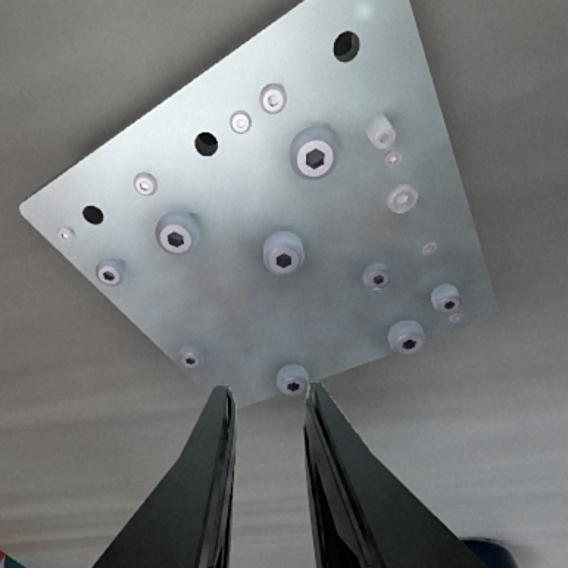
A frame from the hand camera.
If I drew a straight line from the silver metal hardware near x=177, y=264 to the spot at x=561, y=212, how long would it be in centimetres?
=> Approximately 14.8cm.
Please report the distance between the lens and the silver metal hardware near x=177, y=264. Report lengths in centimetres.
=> Depth: 13.2cm.
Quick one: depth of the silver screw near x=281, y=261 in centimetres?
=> The silver screw near x=281, y=261 sits about 12.7cm away.
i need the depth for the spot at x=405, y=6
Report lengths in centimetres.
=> Maybe 9.8cm.
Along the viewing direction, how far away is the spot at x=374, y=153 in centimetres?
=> Approximately 11.5cm.
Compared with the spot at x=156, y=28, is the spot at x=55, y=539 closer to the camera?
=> no
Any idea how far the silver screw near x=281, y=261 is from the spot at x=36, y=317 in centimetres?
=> They're about 13.8cm apart.
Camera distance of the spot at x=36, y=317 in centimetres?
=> It's 19.1cm away.
